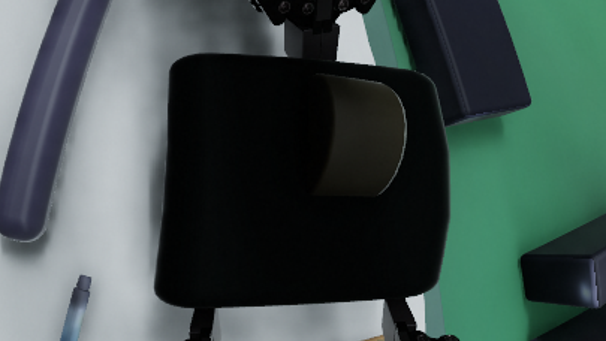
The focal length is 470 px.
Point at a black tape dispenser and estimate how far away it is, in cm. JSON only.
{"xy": [238, 214], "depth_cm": 15.4}
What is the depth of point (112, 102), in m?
0.206
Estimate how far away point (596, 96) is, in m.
0.338
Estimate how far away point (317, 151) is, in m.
0.153
